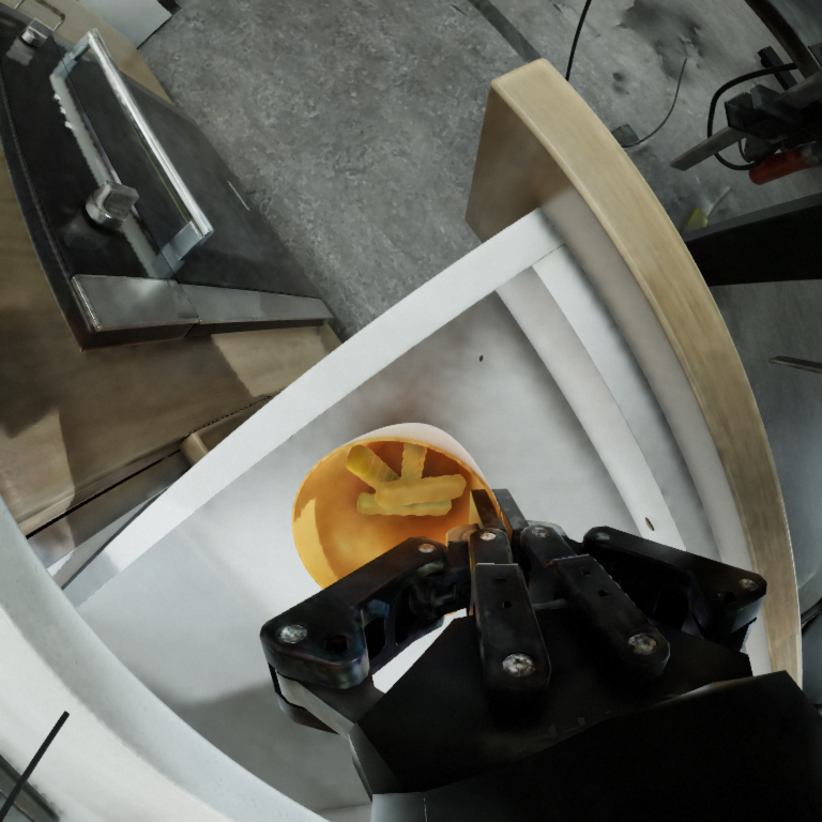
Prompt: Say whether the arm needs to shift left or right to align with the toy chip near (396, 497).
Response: left

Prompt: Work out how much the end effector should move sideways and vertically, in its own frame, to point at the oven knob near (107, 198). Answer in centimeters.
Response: left: 26.2 centimeters and up: 18.5 centimeters

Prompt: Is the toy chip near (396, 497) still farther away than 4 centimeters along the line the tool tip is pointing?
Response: nope

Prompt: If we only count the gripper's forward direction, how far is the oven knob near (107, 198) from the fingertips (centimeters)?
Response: 10.8 centimeters

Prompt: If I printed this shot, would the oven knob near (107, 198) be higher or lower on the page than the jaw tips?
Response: higher

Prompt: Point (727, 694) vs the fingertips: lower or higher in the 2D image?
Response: lower

